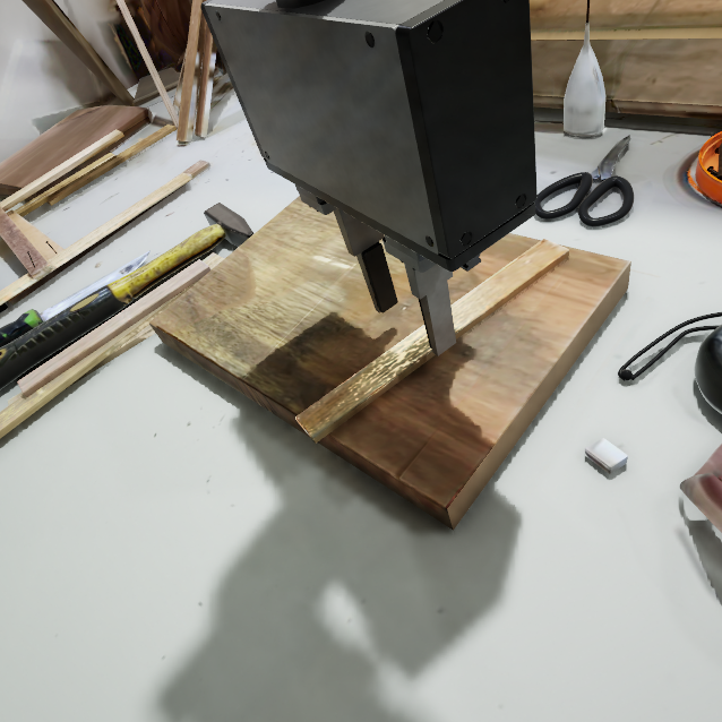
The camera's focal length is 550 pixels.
Question: How far is the thick brown board seen at column 433, row 430 to the surface at column 301, row 230? Tell me briefly.
Answer: Somewhere around 23.7 cm.

Question: How far is the surface at column 216, row 638 to the surface at column 347, row 256? Tell me briefly.
Answer: Somewhere around 26.7 cm.

Question: How far is the surface at column 72, row 429 to the surface at column 637, row 50? Tell me briefly.
Answer: Somewhere around 54.7 cm.

